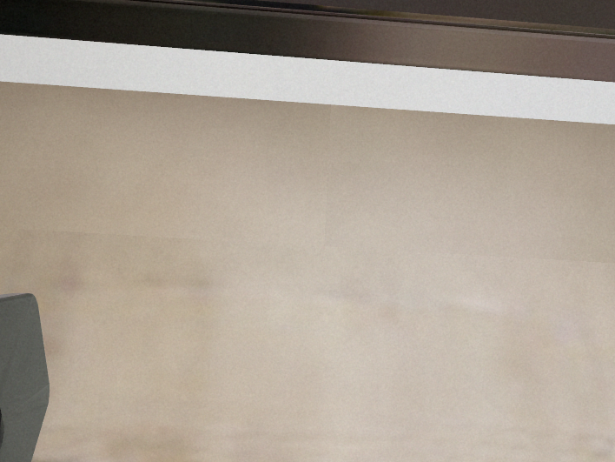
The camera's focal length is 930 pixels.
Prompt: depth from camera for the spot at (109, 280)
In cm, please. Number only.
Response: 112.9

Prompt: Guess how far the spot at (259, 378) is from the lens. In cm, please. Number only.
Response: 106.5

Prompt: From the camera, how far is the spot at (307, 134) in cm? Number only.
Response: 126.0

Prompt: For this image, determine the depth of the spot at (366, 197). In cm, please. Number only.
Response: 120.7

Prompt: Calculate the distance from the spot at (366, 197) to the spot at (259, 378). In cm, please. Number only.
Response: 28.7

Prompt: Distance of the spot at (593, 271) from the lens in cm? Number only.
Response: 115.5

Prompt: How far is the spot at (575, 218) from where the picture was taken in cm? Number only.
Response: 119.8

